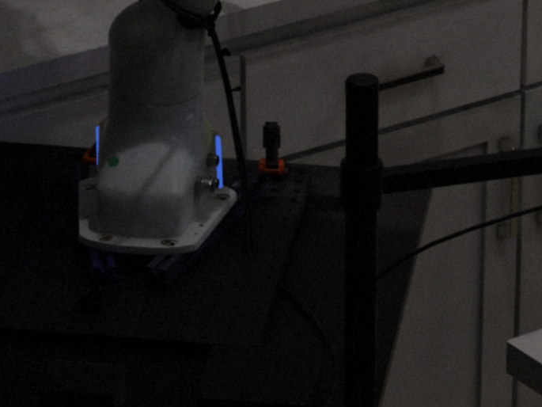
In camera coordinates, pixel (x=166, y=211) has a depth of four hundred five centimetres.
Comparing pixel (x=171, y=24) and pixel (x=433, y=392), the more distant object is pixel (x=433, y=392).
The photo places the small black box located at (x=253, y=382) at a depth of three hundred seventy-nine centimetres.
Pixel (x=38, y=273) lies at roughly four hundred six centimetres from the camera.
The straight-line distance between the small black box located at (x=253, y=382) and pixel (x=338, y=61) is ninety-nine centimetres.
